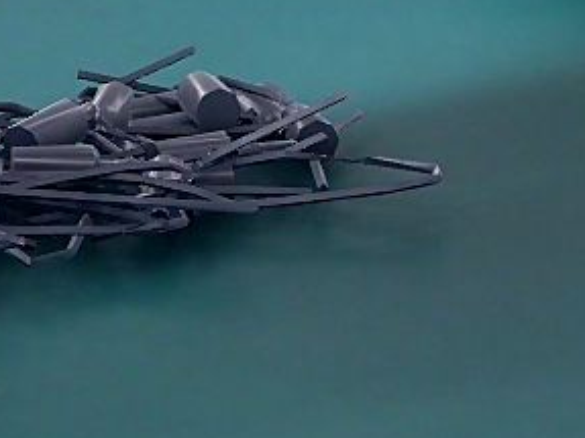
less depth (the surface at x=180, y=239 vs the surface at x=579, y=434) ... surface at x=579, y=434
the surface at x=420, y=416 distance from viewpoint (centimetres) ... 33.0
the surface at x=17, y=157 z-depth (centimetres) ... 38.9
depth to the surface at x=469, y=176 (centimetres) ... 40.9
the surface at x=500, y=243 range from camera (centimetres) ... 38.3
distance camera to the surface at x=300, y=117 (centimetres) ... 40.8
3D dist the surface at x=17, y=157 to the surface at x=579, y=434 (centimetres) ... 9.0
